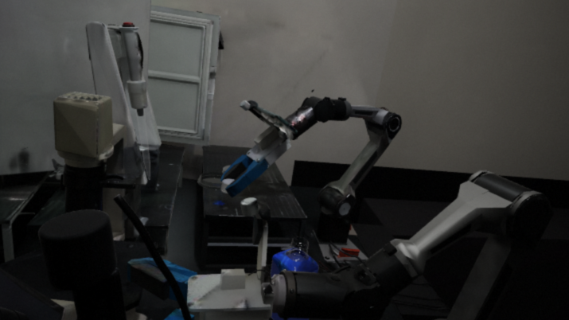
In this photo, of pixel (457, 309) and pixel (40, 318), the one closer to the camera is pixel (40, 318).
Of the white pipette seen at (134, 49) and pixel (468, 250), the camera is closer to the white pipette seen at (134, 49).
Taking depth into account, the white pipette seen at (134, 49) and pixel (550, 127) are 1.83 metres apart.
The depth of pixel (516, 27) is 1.50 metres.
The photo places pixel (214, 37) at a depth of 1.16 metres.
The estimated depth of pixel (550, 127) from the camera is 1.69 metres.
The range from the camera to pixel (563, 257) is 1.51 metres.
